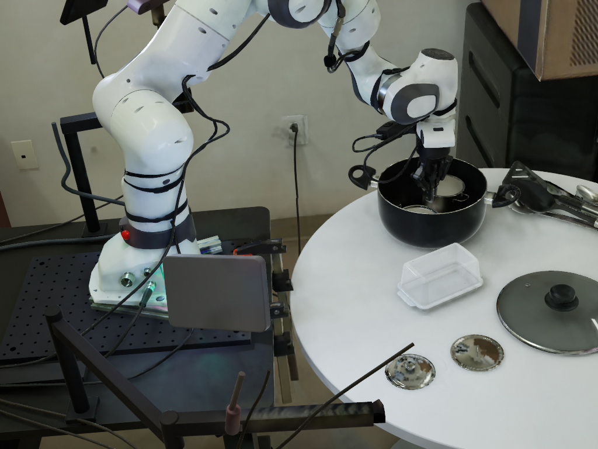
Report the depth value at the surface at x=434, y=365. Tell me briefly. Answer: The surface at x=434, y=365 sits about 5.2 ft away.
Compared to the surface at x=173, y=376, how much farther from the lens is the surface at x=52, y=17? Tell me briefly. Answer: It's 3.9 ft deeper.
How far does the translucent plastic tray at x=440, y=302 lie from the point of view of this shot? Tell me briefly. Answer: Somewhere near 5.6 ft.
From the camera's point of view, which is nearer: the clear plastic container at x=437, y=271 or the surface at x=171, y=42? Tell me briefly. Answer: The surface at x=171, y=42 is nearer the lens.
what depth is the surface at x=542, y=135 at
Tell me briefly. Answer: Roughly 7.5 ft.
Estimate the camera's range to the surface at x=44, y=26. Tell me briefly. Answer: I'd estimate 8.8 ft.
